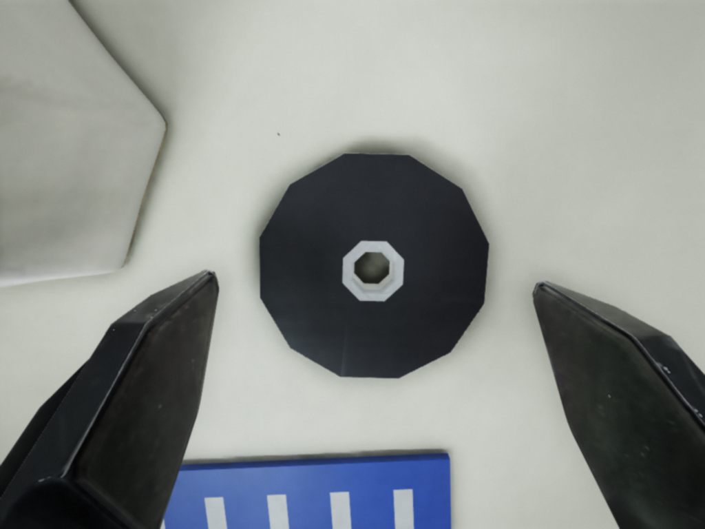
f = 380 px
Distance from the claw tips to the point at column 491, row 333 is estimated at 44 mm.
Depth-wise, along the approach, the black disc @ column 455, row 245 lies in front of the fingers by 10 mm.
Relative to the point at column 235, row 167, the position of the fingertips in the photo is lower.
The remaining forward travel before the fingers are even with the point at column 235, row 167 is 31 mm.
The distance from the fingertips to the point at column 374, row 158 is 33 mm.
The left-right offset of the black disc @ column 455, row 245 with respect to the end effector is 22 mm right.
